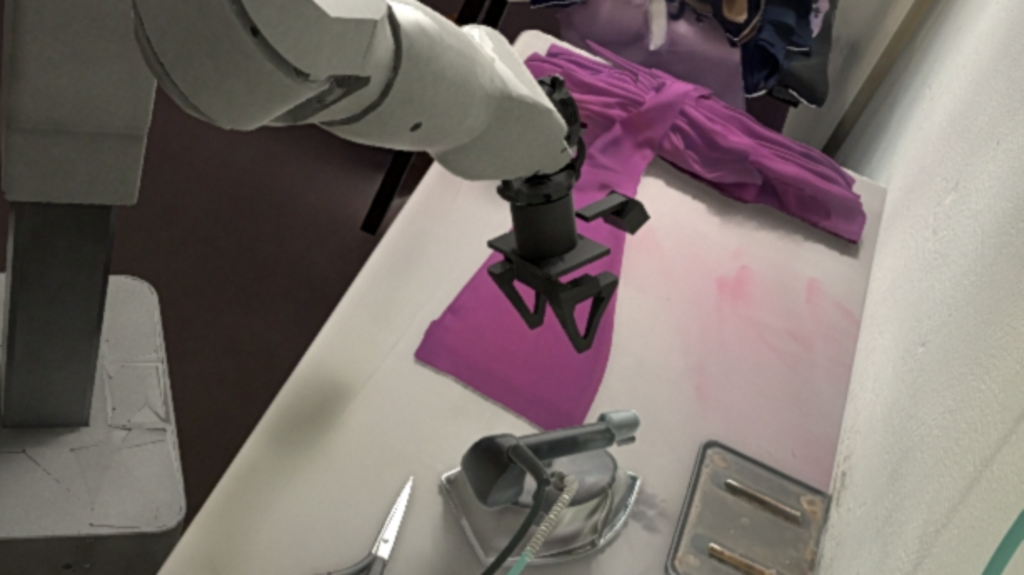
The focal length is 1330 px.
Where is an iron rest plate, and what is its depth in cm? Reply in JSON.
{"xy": [731, 559], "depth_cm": 140.0}
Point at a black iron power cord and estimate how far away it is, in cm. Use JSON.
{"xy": [532, 462], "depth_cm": 120.0}
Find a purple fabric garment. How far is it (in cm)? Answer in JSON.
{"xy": [791, 170], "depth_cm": 181.9}
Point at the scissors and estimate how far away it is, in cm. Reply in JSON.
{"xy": [377, 555], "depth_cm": 129.2}
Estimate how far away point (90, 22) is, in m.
1.382
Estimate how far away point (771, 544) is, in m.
1.434
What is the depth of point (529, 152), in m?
1.083
